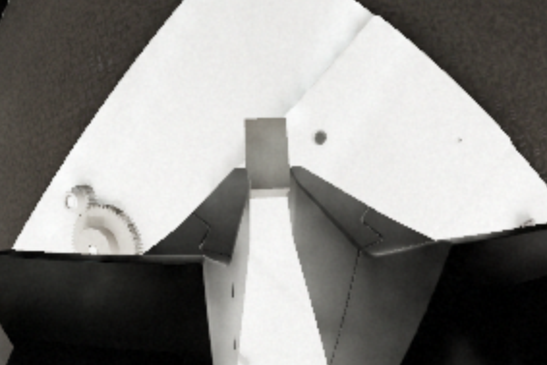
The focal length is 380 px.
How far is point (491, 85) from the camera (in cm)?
18.4
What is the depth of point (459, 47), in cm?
19.0
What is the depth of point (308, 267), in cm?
8.8
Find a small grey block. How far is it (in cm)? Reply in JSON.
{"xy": [267, 159], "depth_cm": 10.5}
